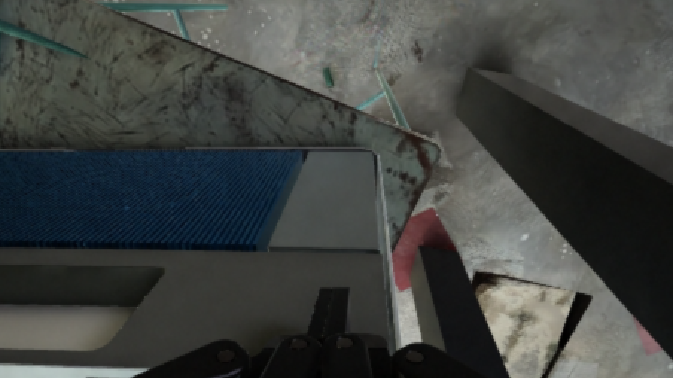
Question: Let me know whether point (323, 23) is farther from the camera than 200 centimeters.
[a] Yes [b] No
Answer: b

Question: Let me know whether point (646, 167) is farther from the camera than 60 centimeters.
[a] No [b] Yes
Answer: a

Question: Let me know whether point (486, 328) is farther from the camera than 40 centimeters.
[a] Yes [b] No
Answer: a

Question: Let me know whether point (308, 131) is farther from the camera than 30 centimeters.
[a] Yes [b] No
Answer: a

